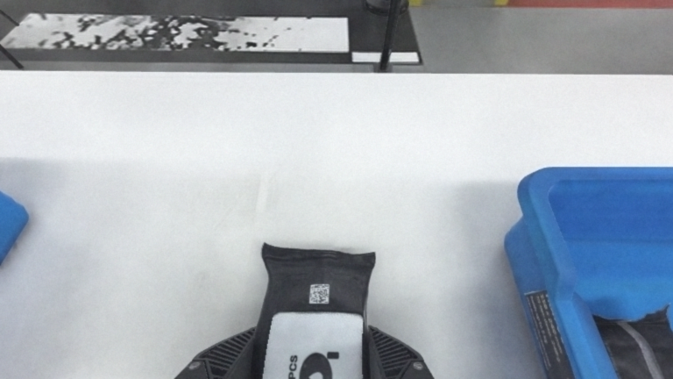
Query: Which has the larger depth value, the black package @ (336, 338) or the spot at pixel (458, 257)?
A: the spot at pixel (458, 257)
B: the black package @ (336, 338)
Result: A
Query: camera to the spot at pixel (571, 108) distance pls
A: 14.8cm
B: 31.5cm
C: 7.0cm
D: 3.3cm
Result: B
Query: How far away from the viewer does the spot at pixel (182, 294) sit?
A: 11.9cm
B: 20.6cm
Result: B
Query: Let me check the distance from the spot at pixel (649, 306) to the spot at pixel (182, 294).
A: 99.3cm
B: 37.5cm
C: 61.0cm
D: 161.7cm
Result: B
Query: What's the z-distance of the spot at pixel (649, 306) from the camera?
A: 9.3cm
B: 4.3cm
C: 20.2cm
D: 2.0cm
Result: C
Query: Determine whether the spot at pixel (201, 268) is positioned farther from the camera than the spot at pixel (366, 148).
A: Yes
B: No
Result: B
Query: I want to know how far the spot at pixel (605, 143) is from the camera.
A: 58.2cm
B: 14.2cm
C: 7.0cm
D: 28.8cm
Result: D
